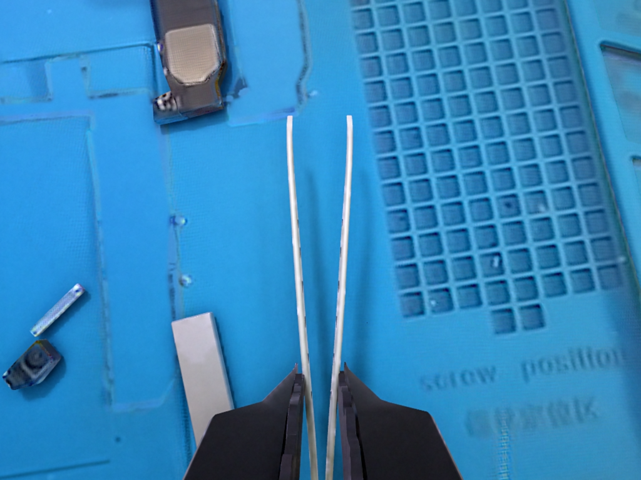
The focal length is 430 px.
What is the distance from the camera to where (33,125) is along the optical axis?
128 millimetres

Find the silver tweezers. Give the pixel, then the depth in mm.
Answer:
[303, 355], 93 mm

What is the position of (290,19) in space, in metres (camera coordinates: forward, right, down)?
(0.133, -0.009, -0.068)

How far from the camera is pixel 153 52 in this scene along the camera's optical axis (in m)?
0.13

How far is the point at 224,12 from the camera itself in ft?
0.44

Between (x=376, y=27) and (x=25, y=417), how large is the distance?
0.493 feet

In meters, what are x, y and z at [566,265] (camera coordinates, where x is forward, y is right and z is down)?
(0.122, 0.070, 0.007)

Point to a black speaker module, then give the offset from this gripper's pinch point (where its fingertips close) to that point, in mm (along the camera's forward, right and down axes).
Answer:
[200, 46], offset (23, -35, -88)

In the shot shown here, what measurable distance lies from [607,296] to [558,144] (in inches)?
1.80

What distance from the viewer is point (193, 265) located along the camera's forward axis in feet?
0.40

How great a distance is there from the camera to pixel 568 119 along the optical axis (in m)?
0.13

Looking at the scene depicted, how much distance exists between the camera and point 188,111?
0.12m

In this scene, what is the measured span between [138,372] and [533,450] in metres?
0.11

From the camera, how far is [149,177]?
4.95 inches

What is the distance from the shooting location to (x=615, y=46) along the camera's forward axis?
0.418 ft

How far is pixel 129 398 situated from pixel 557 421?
0.381ft
